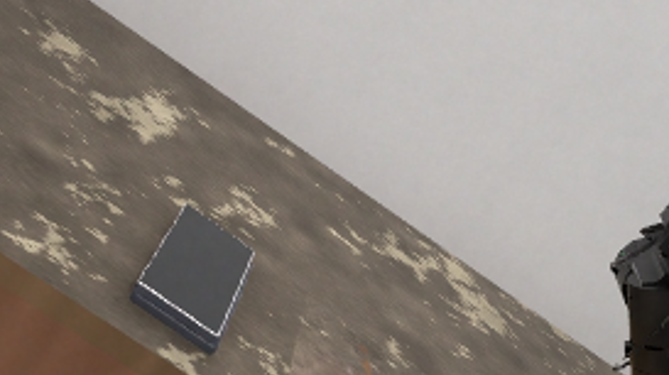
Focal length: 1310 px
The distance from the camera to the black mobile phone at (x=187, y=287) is 100.9 centimetres.
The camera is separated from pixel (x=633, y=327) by 104.0 centimetres.
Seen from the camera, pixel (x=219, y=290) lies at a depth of 103.8 centimetres.
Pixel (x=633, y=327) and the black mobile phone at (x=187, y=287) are 35.4 centimetres apart.
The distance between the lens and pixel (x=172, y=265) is 102.3 centimetres.
